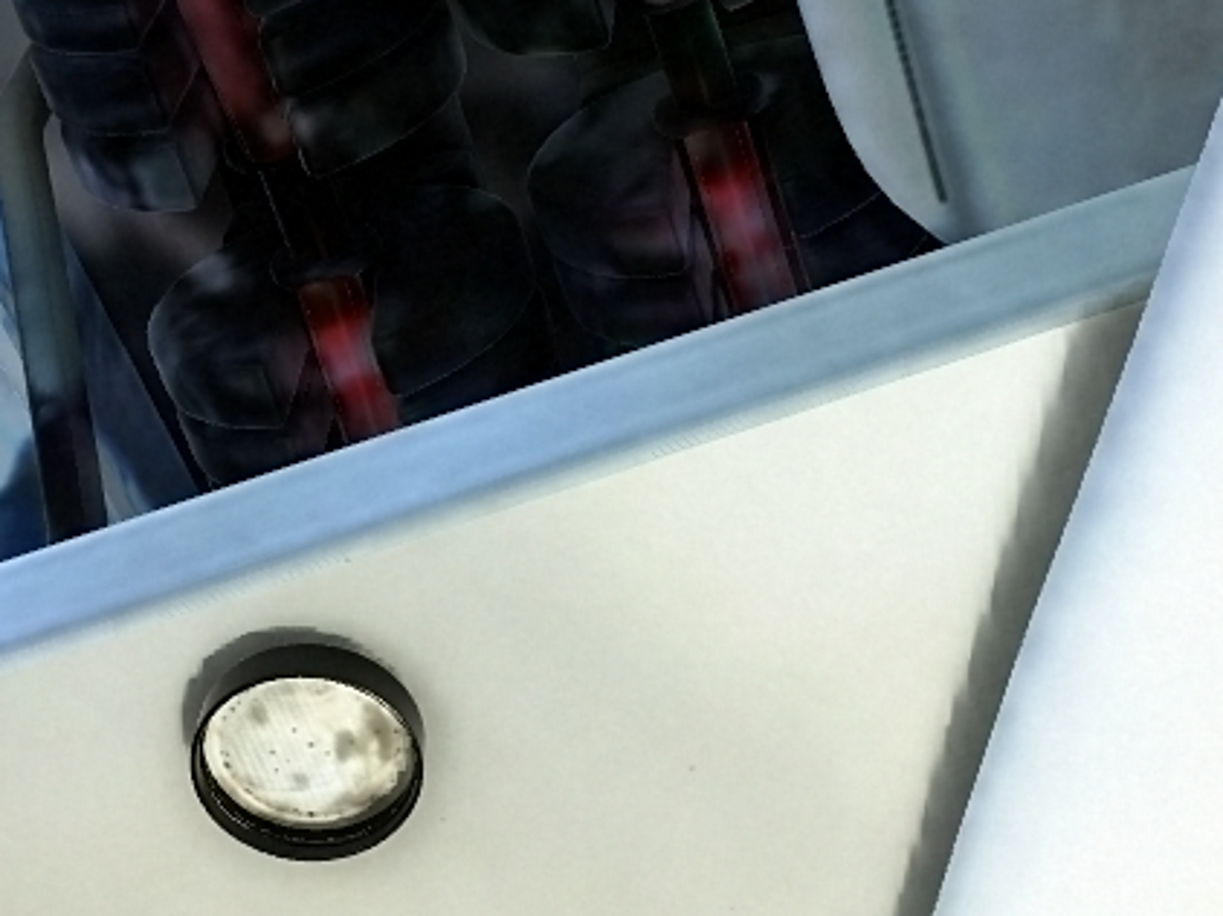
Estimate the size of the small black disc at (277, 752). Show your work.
True size ~ 5.1 cm
Opposite edges: (191, 752), (425, 752)
Size in pixels = 425 - 191 = 234 px
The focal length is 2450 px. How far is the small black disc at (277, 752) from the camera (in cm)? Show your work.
Depth = focal length * true size / size in pixels = 2450 * 5.1 / 234 = 53.4 cm
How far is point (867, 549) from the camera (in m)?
0.528
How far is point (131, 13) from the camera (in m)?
1.099
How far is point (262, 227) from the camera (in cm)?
133.0
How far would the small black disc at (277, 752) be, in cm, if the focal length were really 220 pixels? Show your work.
Depth = focal length * true size / size in pixels = 220 * 5.1 / 234 = 4.8 cm
